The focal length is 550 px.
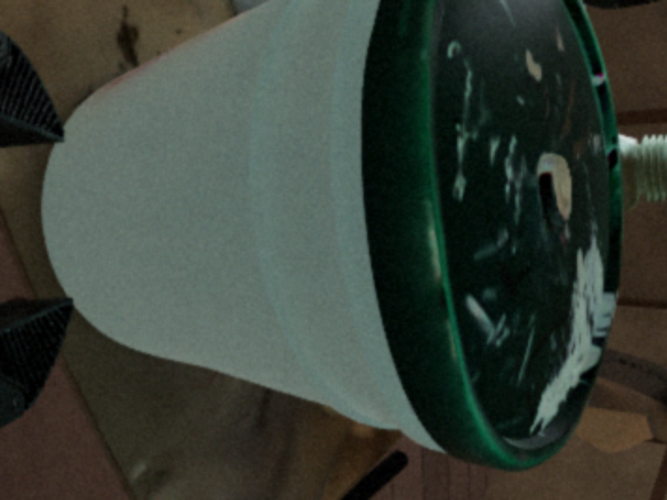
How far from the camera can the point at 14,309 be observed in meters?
0.151

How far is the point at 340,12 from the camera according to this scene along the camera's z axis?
126 millimetres

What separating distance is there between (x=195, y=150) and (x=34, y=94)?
5.4 centimetres

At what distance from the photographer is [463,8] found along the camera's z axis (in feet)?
0.426

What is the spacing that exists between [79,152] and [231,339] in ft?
0.395

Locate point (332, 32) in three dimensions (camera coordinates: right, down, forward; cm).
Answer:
(0.1, -5.1, 12.5)

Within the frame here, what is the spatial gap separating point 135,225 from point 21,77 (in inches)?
2.81

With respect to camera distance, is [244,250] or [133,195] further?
[133,195]

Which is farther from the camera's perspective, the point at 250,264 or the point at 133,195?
the point at 133,195

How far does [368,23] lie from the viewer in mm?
124

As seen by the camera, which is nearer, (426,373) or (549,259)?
(426,373)

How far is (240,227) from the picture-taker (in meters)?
0.150

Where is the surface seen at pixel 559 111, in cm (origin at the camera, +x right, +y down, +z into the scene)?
(8.0, -4.8, 17.9)

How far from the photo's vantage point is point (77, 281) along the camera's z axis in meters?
0.246

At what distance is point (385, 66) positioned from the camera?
111 millimetres

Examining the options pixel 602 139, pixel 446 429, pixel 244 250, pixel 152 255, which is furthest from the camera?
pixel 602 139

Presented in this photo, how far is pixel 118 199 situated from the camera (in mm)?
199

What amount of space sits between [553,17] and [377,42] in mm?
109

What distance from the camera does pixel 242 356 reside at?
186 mm

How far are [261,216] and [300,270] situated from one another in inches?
0.71

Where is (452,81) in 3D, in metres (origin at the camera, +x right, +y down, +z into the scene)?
(0.028, -0.039, 0.124)

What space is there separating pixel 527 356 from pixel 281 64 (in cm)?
11.0

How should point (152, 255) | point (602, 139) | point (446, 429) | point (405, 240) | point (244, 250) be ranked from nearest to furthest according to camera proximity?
point (405, 240)
point (446, 429)
point (244, 250)
point (152, 255)
point (602, 139)
